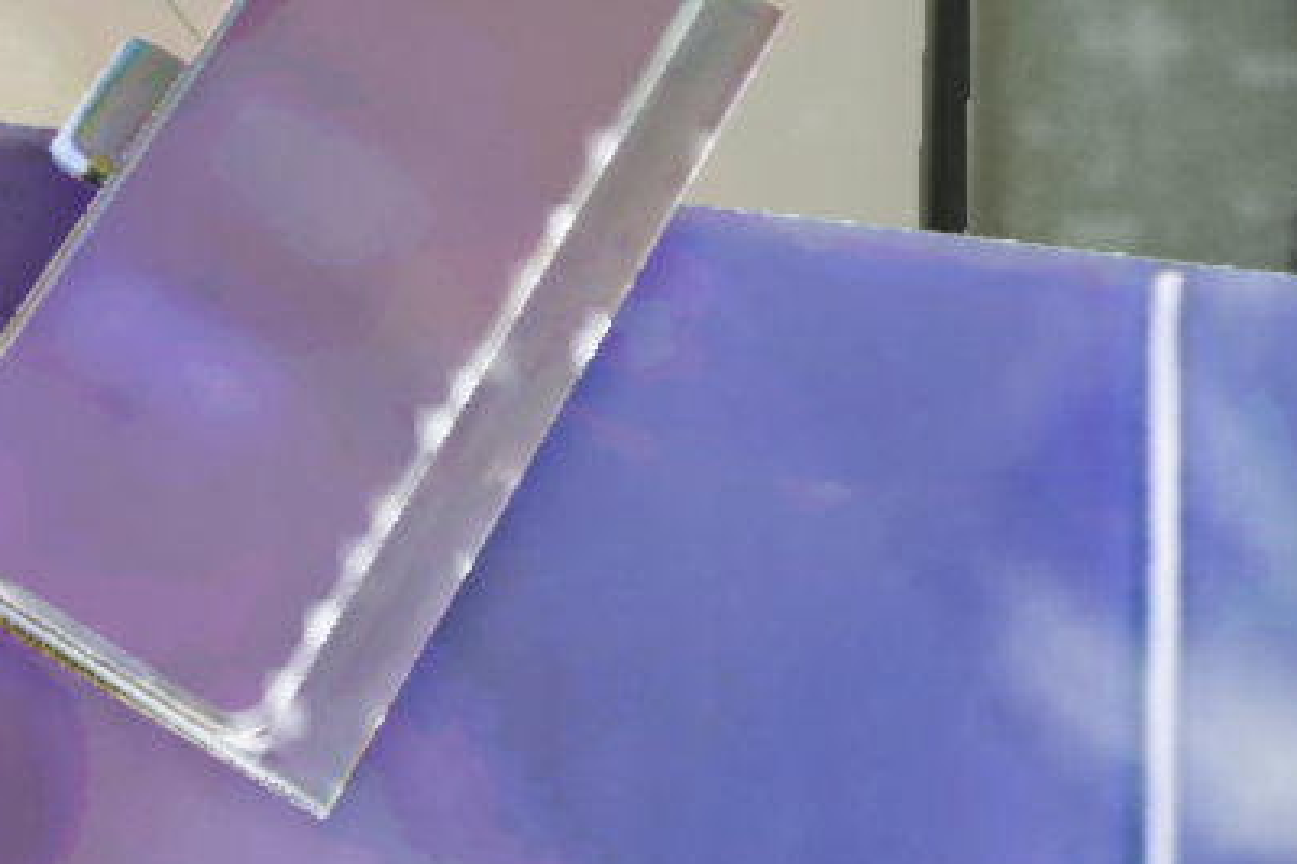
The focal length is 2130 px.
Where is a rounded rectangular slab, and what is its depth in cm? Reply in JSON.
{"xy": [134, 454], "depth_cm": 35.4}
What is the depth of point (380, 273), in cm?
36.8
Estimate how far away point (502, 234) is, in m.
0.373
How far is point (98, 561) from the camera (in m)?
0.348
